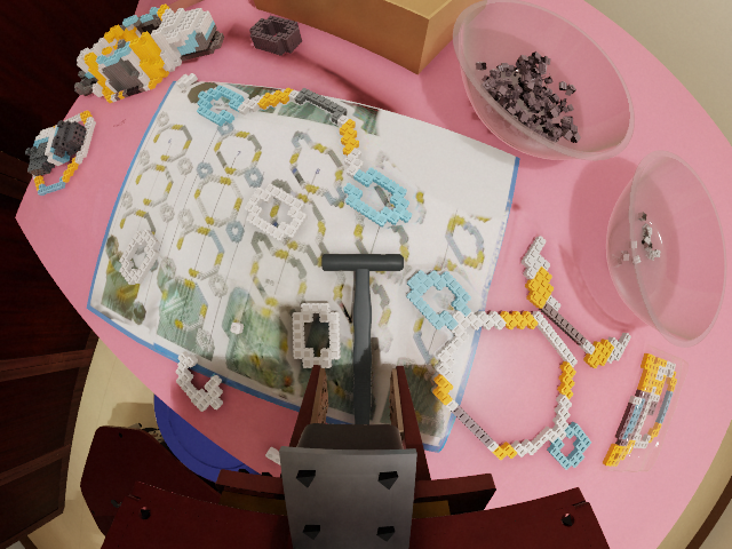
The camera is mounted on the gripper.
up-down alignment to the white closed ring @ (257, 222), tool frame	6.3 cm up
the dark grey hammer @ (334, 262) L-R distance from jaws	1.5 cm left
the white closed ring @ (257, 222) lateral offset from jaws	6.5 cm left
end effector tip to the spot at (413, 291) distance	6.8 cm
